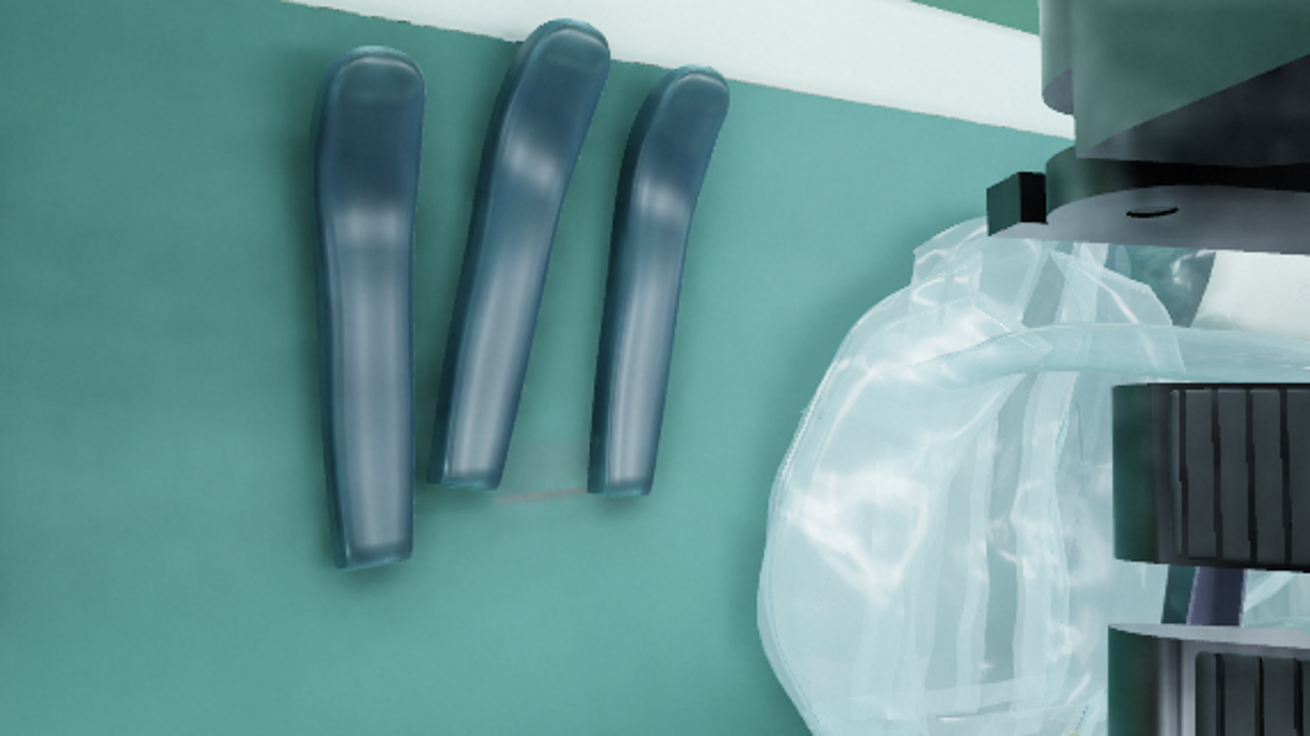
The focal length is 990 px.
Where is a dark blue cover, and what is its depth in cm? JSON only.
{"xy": [361, 358], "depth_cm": 24.6}
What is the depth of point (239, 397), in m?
0.240
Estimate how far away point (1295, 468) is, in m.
0.116
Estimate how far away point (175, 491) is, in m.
0.233
